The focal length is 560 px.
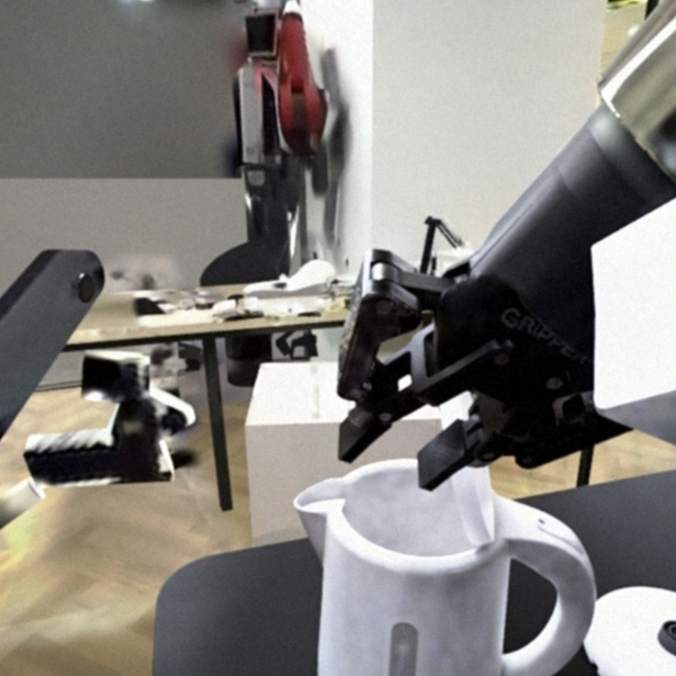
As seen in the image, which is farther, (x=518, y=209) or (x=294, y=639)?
(x=294, y=639)

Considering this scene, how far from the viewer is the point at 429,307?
0.659 feet

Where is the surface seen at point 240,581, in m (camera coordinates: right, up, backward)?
(-0.091, -0.230, -0.531)

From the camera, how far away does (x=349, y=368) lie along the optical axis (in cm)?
21.3

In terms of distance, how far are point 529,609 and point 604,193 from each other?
0.449 metres

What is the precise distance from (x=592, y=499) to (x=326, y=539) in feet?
1.384

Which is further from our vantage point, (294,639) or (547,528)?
(294,639)

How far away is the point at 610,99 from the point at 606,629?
44.6 centimetres

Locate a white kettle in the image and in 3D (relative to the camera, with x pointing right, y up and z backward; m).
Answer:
[402, 537], at (0.053, -0.162, -0.451)

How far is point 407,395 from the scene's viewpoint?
0.222m

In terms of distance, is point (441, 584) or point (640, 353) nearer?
point (640, 353)

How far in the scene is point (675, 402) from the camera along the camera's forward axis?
83mm

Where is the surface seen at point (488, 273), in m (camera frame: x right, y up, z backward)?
(0.051, 0.021, -0.184)

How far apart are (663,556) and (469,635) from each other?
1.101ft

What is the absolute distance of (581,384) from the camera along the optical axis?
217 mm

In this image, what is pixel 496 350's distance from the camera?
0.197 meters

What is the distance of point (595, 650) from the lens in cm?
42.9

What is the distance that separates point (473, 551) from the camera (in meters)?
0.325
